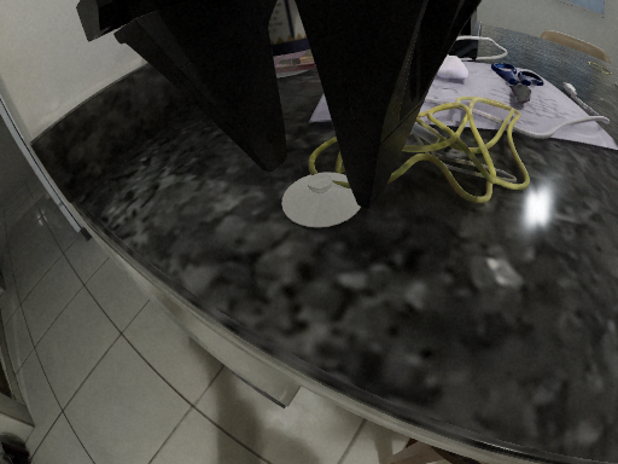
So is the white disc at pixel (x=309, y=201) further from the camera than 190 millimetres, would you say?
no
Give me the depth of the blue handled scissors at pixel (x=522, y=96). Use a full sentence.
The camera sees the blue handled scissors at pixel (x=522, y=96) at a depth of 142 millimetres.
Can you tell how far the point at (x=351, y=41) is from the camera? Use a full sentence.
The point at (x=351, y=41) sits 35 millimetres from the camera.
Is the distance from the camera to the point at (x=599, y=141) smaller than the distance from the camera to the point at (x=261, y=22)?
no
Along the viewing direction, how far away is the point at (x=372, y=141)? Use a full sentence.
The point at (x=372, y=141) has a depth from the camera of 55 millimetres.
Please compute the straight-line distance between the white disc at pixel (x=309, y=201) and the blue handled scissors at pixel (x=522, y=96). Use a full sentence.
A straight line from the white disc at pixel (x=309, y=201) to the blue handled scissors at pixel (x=522, y=96) would be 167 millimetres long.
